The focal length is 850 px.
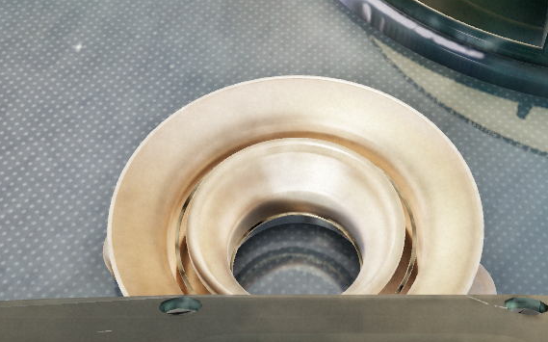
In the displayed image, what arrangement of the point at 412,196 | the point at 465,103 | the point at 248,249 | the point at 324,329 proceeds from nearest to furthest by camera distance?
1. the point at 324,329
2. the point at 412,196
3. the point at 248,249
4. the point at 465,103

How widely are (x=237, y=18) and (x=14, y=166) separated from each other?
3.32 inches

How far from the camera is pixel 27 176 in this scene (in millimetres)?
237

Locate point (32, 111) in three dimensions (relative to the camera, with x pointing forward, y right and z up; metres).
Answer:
(0.251, -0.071, 0.018)

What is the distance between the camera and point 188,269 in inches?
8.10

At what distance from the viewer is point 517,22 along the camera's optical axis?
0.297 metres

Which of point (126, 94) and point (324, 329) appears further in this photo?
point (126, 94)

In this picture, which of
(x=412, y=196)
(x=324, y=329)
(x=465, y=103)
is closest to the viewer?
(x=324, y=329)

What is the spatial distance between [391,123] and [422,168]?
1.4cm

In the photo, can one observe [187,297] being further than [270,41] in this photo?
No

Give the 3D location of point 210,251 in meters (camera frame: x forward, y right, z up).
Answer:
(0.194, -0.014, -0.018)

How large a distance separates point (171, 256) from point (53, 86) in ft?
0.276

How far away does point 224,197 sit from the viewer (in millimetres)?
204

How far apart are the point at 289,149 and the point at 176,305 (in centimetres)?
14.6

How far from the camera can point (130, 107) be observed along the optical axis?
0.826 ft

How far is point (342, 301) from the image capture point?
61 mm

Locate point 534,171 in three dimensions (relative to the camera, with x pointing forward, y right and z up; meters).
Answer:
(0.238, 0.073, 0.000)

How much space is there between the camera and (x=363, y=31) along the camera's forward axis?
0.271m

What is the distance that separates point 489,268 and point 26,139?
0.133 meters

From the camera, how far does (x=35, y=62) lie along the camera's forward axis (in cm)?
26.3

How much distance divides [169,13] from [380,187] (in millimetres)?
111

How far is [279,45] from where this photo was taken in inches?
10.50
